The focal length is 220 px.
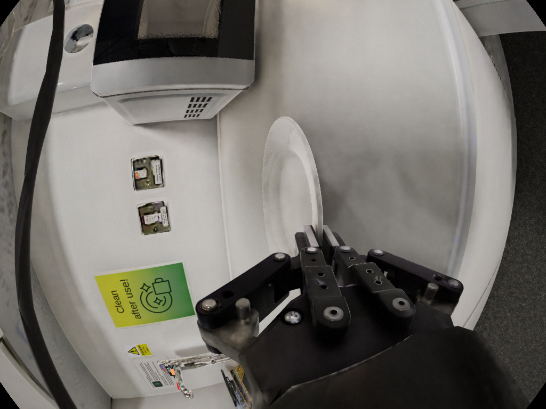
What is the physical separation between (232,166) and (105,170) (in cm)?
34.3

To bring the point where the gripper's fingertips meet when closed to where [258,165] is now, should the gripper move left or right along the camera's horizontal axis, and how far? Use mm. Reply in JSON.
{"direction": "left", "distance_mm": 54}

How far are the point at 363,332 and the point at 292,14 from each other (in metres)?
0.31

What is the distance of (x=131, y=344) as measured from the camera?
0.56 meters

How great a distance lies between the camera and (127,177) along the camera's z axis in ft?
1.63

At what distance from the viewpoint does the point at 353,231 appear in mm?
184

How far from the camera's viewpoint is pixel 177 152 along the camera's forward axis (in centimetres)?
54.5

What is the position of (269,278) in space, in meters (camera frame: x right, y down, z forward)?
(-0.002, 0.034, 0.099)

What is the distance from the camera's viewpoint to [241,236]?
1.638 ft

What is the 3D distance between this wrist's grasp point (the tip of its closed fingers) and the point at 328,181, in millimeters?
64

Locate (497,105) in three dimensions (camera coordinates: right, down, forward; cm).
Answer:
(29.9, -13.2, 16.9)

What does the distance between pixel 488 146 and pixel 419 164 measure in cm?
12.3

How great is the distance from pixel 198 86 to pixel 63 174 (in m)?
0.48

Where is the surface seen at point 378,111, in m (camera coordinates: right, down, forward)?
(0.076, -0.067, 0.140)

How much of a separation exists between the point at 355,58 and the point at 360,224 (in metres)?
0.14

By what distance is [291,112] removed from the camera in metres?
0.24

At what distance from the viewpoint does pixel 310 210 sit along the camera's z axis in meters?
0.20

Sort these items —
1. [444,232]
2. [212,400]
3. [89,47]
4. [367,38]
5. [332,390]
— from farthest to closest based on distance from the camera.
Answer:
1. [212,400]
2. [89,47]
3. [367,38]
4. [444,232]
5. [332,390]

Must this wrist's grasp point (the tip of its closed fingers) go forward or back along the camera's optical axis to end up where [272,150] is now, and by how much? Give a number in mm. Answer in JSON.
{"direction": "forward", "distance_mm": 101}

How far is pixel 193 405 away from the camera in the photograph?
602 millimetres

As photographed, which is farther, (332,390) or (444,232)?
(444,232)

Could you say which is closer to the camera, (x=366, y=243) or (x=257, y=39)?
(x=366, y=243)

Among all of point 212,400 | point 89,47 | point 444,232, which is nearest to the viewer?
point 444,232

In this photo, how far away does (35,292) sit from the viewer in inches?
14.06

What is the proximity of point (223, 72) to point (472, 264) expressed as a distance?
0.40m

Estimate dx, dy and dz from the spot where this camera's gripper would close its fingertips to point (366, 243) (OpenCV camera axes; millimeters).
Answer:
(46, 7, 4)

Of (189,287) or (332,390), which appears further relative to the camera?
(189,287)
